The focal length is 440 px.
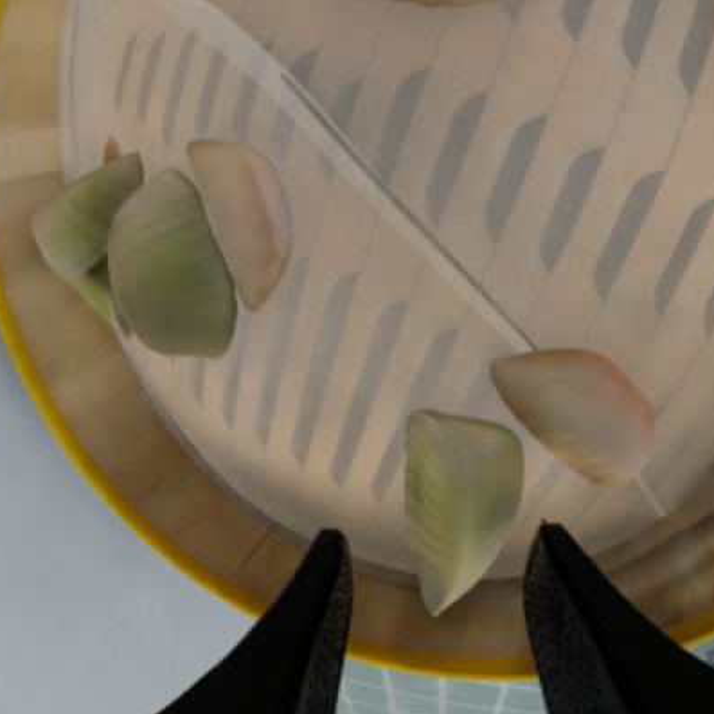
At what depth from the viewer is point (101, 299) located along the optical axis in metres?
0.119

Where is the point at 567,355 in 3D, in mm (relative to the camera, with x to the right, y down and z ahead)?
(43, 0, 85)

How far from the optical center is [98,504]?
6.33 inches

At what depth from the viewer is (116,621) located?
161mm

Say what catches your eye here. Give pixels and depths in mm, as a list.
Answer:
- green dumpling (455,526): 97 mm

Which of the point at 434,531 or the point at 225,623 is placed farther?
the point at 225,623

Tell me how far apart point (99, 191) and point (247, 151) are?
0.169ft

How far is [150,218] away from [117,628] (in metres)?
0.182

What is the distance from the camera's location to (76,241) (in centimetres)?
10.9

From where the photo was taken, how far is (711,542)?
0.077 m

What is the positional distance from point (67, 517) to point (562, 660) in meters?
0.174

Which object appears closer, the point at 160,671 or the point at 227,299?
the point at 227,299

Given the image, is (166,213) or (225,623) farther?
(225,623)

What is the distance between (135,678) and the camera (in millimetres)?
164

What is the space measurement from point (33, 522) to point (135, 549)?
5.8cm

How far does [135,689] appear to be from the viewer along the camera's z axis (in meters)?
0.162

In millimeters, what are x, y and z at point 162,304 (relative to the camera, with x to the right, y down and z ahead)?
(-49, -12, 103)

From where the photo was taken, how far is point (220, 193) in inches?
3.51
